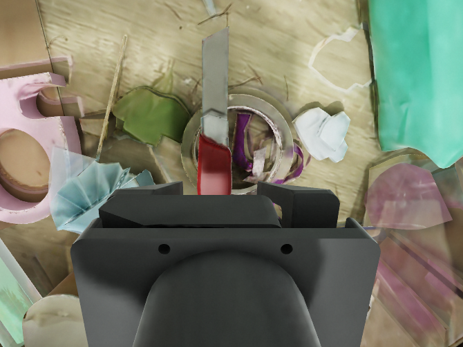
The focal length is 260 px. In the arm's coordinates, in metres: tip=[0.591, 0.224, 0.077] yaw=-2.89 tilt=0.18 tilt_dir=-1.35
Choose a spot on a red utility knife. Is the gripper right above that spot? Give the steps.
Red utility knife: pixel (216, 171)
Going straight down, the gripper lands at: (219, 184)
Offset right in the image: about -0.002 m
Offset up in the image: about 0.012 m
Image right, in the arm's axes = (cos(yaw), sin(yaw)) = (cos(-2.89), sin(-2.89)) = (-0.969, -0.249)
Image up, in the arm's axes = (-sin(yaw), cos(yaw)) = (0.249, -0.969)
Move = offset right * image right + offset up * image up = -0.002 * (-0.969, -0.249) + 0.012 * (0.249, -0.969) = (0.005, -0.011) m
Target = tip + move = (0.591, 0.224) + (0.005, -0.011) = (0.596, 0.213) m
Length of the move = sqrt(0.005^2 + (-0.011)^2) = 0.012 m
Lined up (within 0.02 m)? 0.012 < 0.02, so yes
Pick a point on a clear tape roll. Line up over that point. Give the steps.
Clear tape roll: pixel (282, 164)
Going straight down, the gripper lands at: (219, 184)
Offset right in the image: about 0.055 m
Offset up in the image: about 0.012 m
Image right, in the arm's axes = (cos(yaw), sin(yaw)) = (cos(-2.89), sin(-2.89)) = (-0.969, -0.249)
Image up, in the arm's axes = (-sin(yaw), cos(yaw)) = (0.249, -0.969)
Move = offset right * image right + offset up * image up = 0.055 * (-0.969, -0.249) + 0.012 * (0.249, -0.969) = (-0.050, -0.025) m
Target = tip + move = (0.591, 0.224) + (-0.050, -0.025) = (0.541, 0.199) m
Length of the move = sqrt((-0.050)^2 + (-0.025)^2) = 0.056 m
Already lined up (within 0.02 m)? 0.056 >= 0.02, so no
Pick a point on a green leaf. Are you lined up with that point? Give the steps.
Green leaf: pixel (139, 113)
Going straight down, the gripper lands at: (219, 184)
Offset right in the image: about -0.067 m
Offset up in the image: about 0.056 m
Image right, in the arm's axes = (cos(yaw), sin(yaw)) = (cos(-2.89), sin(-2.89)) = (-0.969, -0.249)
Image up, in the arm's axes = (-sin(yaw), cos(yaw)) = (0.249, -0.969)
Move = offset right * image right + offset up * image up = -0.067 * (-0.969, -0.249) + 0.056 * (0.249, -0.969) = (0.079, -0.038) m
Target = tip + move = (0.591, 0.224) + (0.079, -0.038) = (0.670, 0.186) m
Length of the move = sqrt(0.079^2 + (-0.038)^2) = 0.088 m
Lined up (within 0.02 m)? 0.088 >= 0.02, so no
